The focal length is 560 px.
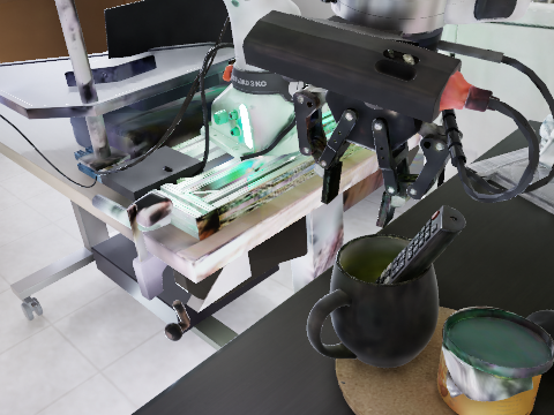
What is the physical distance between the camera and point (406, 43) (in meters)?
0.34

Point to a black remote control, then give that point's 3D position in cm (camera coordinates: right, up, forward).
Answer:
[403, 265], at (11.4, -5.3, 50.8)

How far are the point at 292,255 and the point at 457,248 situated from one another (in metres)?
0.32

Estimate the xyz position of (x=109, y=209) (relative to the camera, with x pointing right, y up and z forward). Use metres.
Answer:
(-0.267, -0.003, 0.873)

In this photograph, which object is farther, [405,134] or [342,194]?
[342,194]

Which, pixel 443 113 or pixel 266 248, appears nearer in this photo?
pixel 443 113

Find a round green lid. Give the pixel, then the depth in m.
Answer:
[494, 338], 0.487 m

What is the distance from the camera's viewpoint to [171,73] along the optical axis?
1.07 m

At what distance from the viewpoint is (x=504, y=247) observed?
728mm

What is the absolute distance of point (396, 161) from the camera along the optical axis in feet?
1.48

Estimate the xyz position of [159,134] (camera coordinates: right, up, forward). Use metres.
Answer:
(-0.215, 0.135, 1.013)

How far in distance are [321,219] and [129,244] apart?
985mm

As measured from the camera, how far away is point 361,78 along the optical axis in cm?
32.6

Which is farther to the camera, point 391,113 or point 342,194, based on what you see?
point 342,194

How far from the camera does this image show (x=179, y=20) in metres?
1.25

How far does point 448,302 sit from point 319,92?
31.7 centimetres

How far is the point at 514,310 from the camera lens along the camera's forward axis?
0.63 m

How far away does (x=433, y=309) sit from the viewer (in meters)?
0.52

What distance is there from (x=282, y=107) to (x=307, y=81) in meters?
0.56
